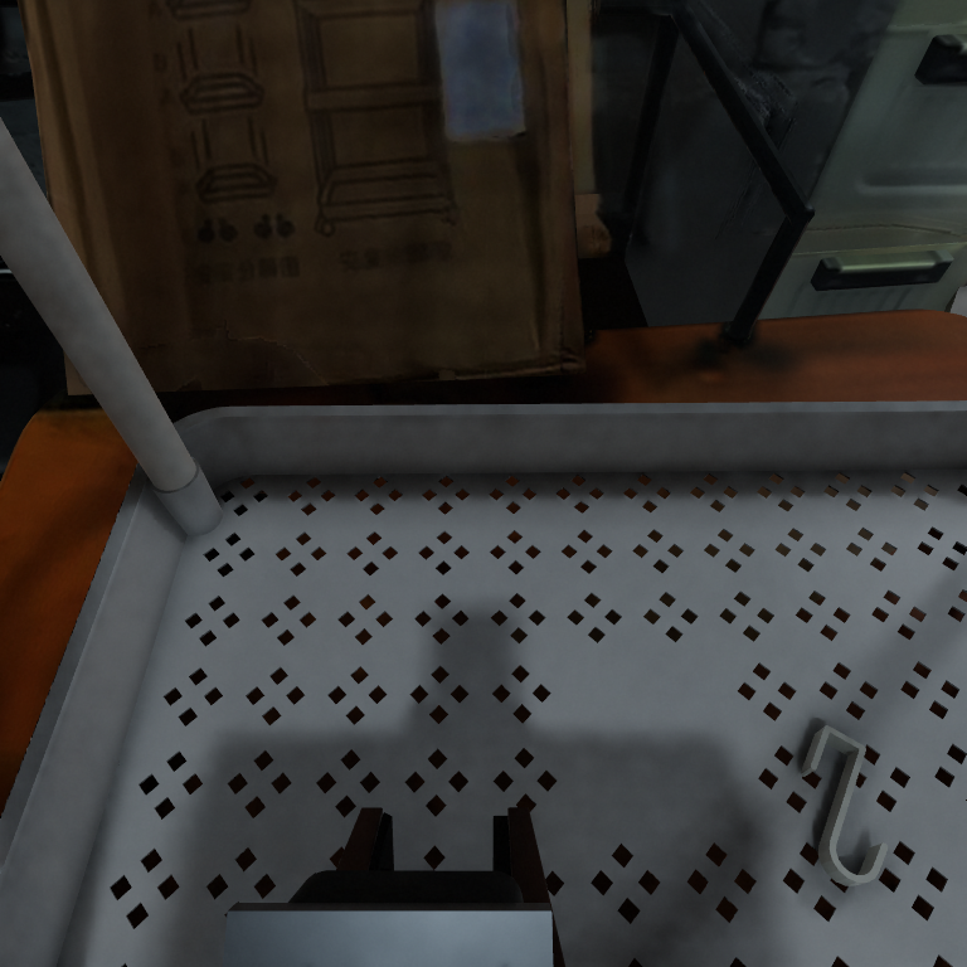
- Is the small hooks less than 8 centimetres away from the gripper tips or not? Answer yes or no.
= no
